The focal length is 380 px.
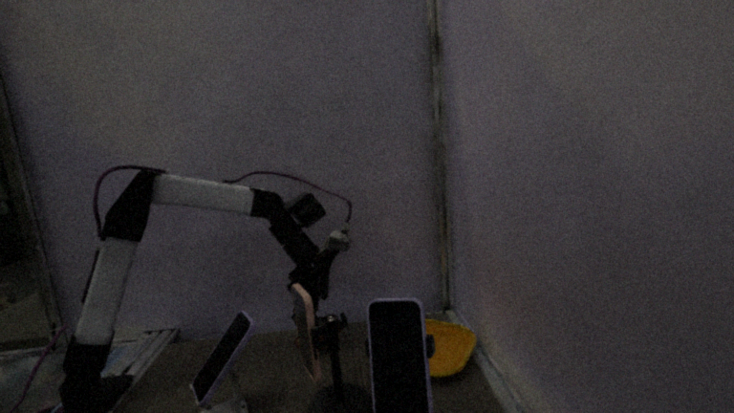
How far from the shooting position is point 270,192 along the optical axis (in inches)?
31.03

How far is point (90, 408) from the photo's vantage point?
0.69m

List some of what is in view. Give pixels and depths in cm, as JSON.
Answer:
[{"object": "white phone stand", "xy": [237, 399], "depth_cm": 67.7}, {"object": "lavender phone", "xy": [401, 329], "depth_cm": 48.4}, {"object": "pink phone", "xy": [304, 311], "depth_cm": 59.7}]

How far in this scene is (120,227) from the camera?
662 mm

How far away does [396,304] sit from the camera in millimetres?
490

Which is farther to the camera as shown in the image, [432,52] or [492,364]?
[432,52]

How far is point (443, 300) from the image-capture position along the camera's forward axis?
3.421ft

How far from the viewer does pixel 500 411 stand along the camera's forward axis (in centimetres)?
64.2

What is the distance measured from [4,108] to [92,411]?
0.70 m

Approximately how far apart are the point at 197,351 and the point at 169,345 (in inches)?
3.63

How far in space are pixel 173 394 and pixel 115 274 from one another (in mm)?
267

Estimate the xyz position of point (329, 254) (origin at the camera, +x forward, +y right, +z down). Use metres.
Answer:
(0.881, -0.087, 0.111)

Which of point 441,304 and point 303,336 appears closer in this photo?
point 303,336

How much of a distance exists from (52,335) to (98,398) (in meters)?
0.40

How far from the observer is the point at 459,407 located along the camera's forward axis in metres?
0.66

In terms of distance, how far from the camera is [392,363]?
48.4 cm

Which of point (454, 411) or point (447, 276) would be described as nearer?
point (454, 411)

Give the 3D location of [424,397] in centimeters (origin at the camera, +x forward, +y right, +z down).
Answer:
(46.5, 7.0, 23.2)
